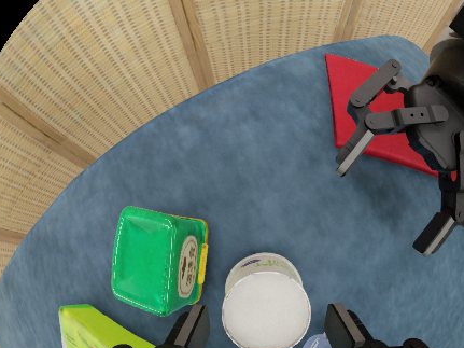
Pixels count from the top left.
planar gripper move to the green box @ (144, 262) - Left 9 cm and up 2 cm
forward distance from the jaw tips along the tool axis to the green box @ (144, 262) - 3 cm
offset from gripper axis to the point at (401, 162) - Right 18 cm and up 11 cm
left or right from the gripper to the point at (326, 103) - Right
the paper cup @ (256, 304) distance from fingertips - 1 cm
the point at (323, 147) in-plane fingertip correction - Right 7 cm and up 12 cm
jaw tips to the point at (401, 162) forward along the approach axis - 13 cm
